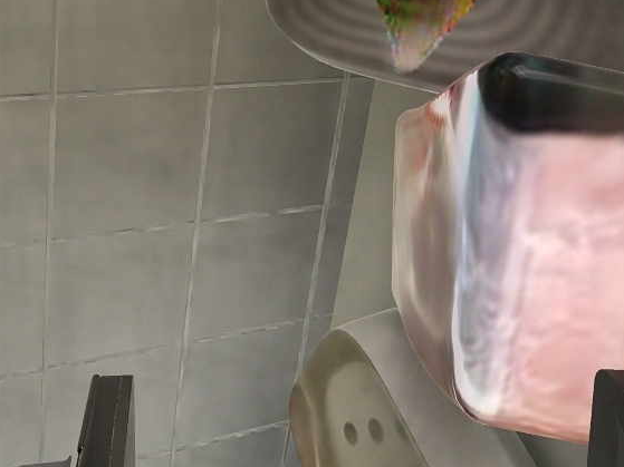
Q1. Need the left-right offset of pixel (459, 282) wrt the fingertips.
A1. Roughly 3.5 centimetres right for pixel (459, 282).

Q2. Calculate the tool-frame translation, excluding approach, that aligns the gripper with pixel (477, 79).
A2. Move the gripper 3.8 centimetres right and 5.2 centimetres up.

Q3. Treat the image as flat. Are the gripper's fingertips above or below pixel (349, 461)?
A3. In the image, the gripper's fingertips are above pixel (349, 461).

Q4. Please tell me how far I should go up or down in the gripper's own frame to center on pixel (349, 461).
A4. Move the gripper 11.2 centimetres down.

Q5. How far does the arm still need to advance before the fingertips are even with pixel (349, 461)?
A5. 18.8 centimetres more.

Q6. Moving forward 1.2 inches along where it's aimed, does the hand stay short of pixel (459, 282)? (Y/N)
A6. Y

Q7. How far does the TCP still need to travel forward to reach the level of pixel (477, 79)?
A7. Around 6.2 centimetres to go.

